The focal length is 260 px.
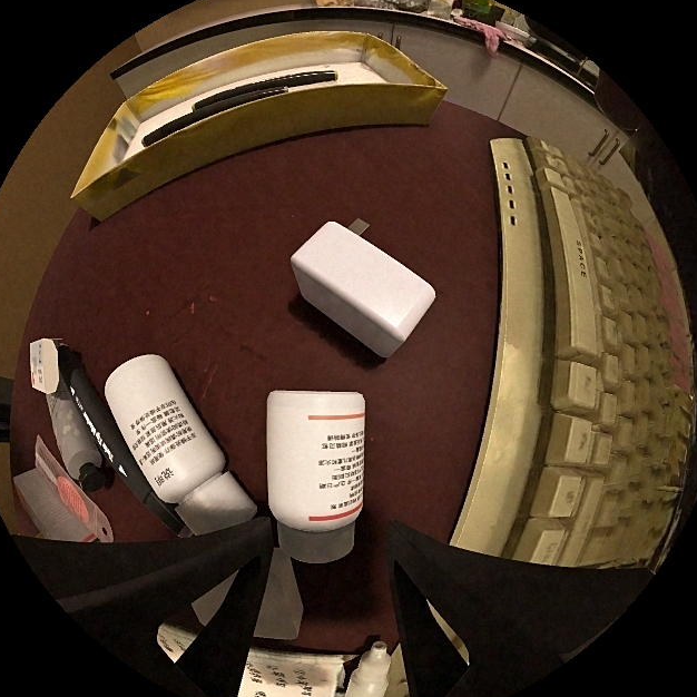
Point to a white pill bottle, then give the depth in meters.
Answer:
(321, 460), 0.072 meters

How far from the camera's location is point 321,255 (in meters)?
0.08

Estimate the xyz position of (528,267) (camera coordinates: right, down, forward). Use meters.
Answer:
(0.095, -0.043, 0.112)

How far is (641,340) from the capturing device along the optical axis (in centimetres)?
8.5

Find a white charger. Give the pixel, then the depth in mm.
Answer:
(375, 304), 79 mm

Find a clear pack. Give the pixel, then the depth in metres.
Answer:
(96,513), 0.084 metres

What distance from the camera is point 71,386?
0.09 metres

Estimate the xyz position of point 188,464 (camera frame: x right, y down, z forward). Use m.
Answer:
(-0.056, 0.040, 0.074)

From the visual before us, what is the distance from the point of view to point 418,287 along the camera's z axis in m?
0.08

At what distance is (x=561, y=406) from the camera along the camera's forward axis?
85 mm

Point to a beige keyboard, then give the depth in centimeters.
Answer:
[566,481], 7.2 centimeters

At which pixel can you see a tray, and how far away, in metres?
[110,182], 0.106 metres

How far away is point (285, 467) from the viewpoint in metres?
0.07

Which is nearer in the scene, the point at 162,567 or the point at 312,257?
the point at 162,567

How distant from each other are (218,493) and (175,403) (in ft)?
0.12

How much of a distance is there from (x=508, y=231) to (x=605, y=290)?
6.5 centimetres

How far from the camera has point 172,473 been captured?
0.07 m

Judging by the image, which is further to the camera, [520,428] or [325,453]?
[520,428]

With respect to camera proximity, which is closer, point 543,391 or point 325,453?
point 325,453

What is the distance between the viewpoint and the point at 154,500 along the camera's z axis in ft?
0.27

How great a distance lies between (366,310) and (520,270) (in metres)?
0.10
